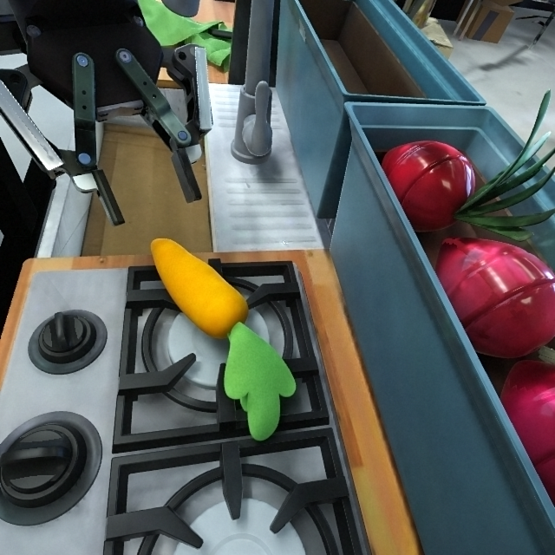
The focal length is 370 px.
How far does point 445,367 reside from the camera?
154 mm

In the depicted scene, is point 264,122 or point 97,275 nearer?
point 97,275

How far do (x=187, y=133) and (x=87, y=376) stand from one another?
181 millimetres

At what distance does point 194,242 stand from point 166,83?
0.24 meters

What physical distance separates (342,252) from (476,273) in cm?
12.4

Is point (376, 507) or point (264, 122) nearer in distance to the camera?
point (376, 507)

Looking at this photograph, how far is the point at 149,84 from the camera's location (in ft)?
0.80

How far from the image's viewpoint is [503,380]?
17.6cm

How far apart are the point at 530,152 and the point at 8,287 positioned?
3.137 ft

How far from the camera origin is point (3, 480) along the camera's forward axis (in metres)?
0.20

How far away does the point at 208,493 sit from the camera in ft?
0.72

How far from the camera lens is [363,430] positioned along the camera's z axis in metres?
0.27

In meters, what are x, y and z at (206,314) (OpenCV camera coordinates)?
(-0.045, 0.023, 0.233)

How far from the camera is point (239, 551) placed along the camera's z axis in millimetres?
200

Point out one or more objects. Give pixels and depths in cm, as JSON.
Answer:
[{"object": "stove knob", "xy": [47, 479], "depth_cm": 19.8}, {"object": "grey tap", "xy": [257, 47], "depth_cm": 35.1}, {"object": "radish", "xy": [430, 200], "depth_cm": 19.6}, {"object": "orange carrot", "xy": [212, 302], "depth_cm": 23.5}]

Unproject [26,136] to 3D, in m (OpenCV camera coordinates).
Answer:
(-0.147, -0.083, 0.217)

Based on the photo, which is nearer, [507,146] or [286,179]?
[507,146]

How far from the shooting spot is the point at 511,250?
0.527 ft
